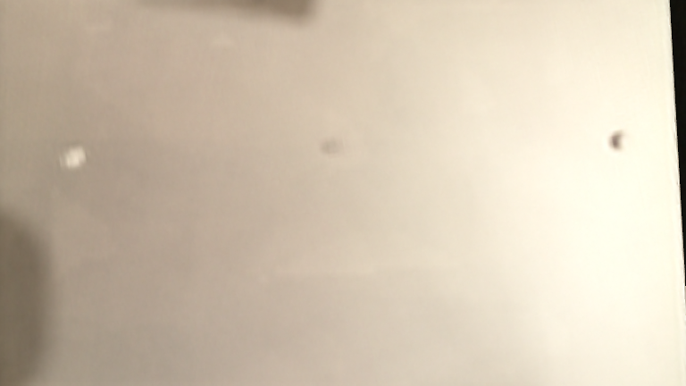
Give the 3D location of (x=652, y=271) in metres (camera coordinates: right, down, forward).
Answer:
(0.045, 0.011, 0.107)

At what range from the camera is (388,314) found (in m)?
0.107

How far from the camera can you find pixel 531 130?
0.108 meters

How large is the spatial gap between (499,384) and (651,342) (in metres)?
0.023

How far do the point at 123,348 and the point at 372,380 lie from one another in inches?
1.42

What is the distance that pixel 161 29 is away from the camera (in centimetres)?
11.0

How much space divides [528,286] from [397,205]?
0.87 inches

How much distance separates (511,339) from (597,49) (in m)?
0.044

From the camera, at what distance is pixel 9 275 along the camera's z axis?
107 mm

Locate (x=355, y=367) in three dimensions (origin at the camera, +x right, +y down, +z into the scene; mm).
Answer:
(2, 25, 106)

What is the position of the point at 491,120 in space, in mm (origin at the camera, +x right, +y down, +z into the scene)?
(22, -11, 109)

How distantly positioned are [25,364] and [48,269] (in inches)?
0.55

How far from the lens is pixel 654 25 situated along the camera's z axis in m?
0.109

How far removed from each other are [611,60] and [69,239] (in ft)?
0.274

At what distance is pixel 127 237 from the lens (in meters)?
0.108

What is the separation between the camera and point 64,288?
10.7cm

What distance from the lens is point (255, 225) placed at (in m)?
0.108

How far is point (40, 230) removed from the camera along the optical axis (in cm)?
10.8
